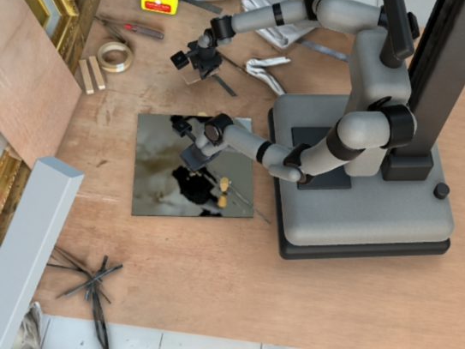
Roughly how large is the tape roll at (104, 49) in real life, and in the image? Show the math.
Physical span ≈ 10.3 cm
Edges: (97, 57), (131, 57)
Span in pixels = 131 - 97 = 34 px
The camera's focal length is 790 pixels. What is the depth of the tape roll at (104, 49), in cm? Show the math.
Depth = focal length × physical span / span in pixels = 790 × 10.3 / 34 = 239.3 cm
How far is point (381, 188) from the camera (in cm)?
217.4
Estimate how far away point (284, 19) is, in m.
2.208
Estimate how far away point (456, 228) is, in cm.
237.9
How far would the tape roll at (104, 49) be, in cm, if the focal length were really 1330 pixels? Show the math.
Depth = focal length × physical span / span in pixels = 1330 × 10.3 / 34 = 402.9 cm
